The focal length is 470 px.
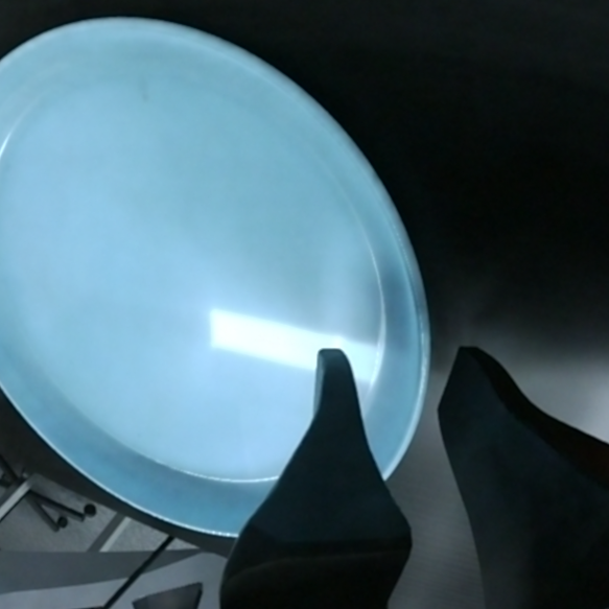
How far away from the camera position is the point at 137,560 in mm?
329

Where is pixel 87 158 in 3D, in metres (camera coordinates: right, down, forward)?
(-0.066, -0.047, 0.131)

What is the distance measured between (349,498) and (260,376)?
9.3cm

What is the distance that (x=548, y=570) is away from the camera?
0.066 metres

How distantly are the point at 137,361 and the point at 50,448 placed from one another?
121 mm

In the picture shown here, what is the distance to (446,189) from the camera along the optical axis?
11.0 centimetres

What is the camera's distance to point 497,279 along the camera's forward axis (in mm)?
115

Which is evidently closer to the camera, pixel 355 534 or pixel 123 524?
pixel 355 534

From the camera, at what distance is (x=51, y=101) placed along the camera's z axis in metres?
0.125

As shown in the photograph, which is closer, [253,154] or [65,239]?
[253,154]

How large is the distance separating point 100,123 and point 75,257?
51mm

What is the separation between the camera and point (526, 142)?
98 mm

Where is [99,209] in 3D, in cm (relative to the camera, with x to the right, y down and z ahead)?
(-6.4, -3.2, 13.9)

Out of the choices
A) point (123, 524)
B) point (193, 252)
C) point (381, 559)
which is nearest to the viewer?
point (381, 559)

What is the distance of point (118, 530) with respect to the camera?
37.92 inches

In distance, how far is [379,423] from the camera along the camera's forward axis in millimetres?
138

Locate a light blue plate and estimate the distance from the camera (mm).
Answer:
(121, 192), 133 mm

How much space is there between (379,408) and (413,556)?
8.3 cm
